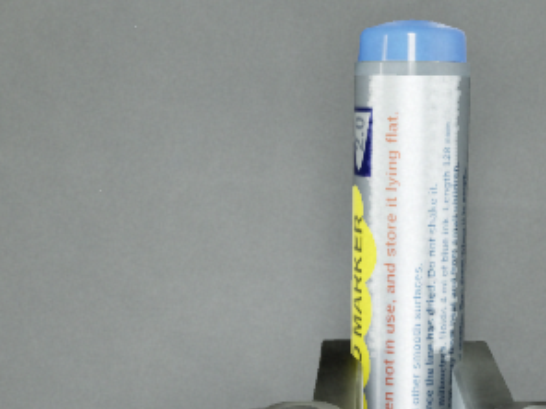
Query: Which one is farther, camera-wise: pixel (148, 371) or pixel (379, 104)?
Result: pixel (148, 371)
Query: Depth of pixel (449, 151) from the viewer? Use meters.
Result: ~0.14 metres
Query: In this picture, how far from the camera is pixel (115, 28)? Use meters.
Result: ~0.20 metres
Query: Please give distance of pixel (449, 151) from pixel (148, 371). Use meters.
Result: ~0.09 metres
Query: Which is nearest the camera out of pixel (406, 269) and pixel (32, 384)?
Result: pixel (406, 269)
